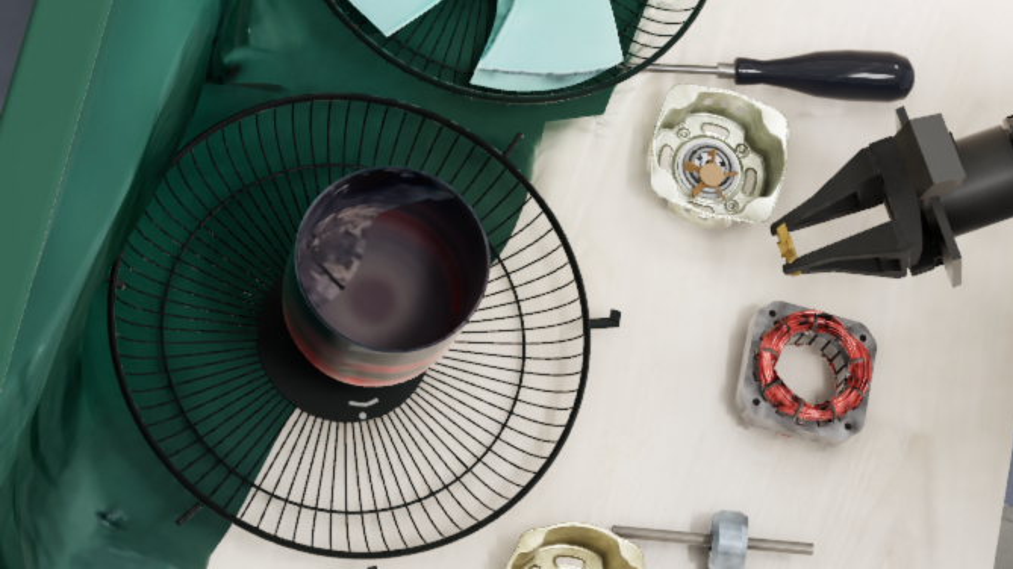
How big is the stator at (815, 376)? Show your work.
True size ≈ 8.2 cm
Edge pixels: (743, 358), (870, 390)
Apparent size = √((870 − 743)² + (390 − 358)²) = 131 px
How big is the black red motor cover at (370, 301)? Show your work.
True size ≈ 13.5 cm
Edge pixels: (333, 378), (434, 175)
Apparent size = √((434 − 333)² + (378 − 175)²) = 227 px
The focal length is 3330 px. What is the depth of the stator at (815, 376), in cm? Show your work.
Depth = focal length × true size ÷ apparent size = 3330 × 8.2 ÷ 131 = 208.4 cm
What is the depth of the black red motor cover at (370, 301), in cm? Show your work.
Depth = focal length × true size ÷ apparent size = 3330 × 13.5 ÷ 227 = 198.0 cm
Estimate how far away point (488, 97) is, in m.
2.092
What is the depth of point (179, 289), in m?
2.043
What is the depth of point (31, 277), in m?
1.556
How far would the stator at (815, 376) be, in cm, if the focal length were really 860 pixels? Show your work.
Depth = focal length × true size ÷ apparent size = 860 × 8.2 ÷ 131 = 53.8 cm
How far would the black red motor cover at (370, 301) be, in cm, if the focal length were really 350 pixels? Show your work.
Depth = focal length × true size ÷ apparent size = 350 × 13.5 ÷ 227 = 20.8 cm
